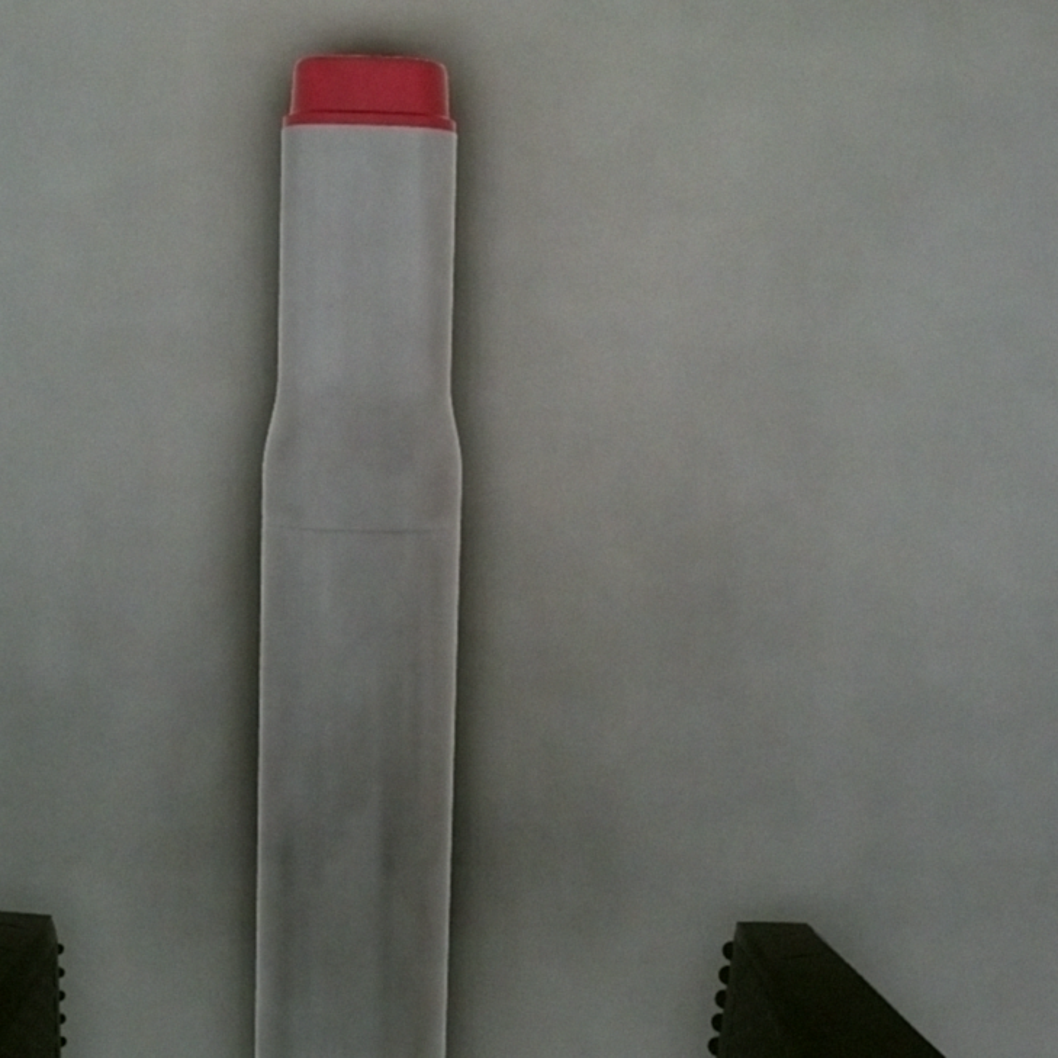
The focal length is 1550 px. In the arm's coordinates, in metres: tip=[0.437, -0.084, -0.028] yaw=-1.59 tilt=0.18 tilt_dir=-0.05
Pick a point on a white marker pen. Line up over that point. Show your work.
White marker pen: pixel (376, 713)
Spot straight below the gripper: (391, 982)
Gap right in the image ≈ -0.001 m
Gap up in the image ≈ 0.023 m
Image right, in the arm's axes = (cos(yaw), sin(yaw)) = (cos(-1.59), sin(-1.59)) = (-0.019, -1.000)
Image up, in the arm's axes = (-sin(yaw), cos(yaw)) = (1.000, -0.019)
Move = gap right × image right + gap up × image up = -0.001 × (-0.019, -1.000) + 0.023 × (1.000, -0.019) = (0.023, 0.001) m
New position = tip + move = (0.437, -0.084) + (0.023, 0.001) = (0.460, -0.083) m
Length of the move = √(0.023² + 0.001²) = 0.023 m
Lined up to begin with (within 0.02 m)? 0.023 ≥ 0.02, so no
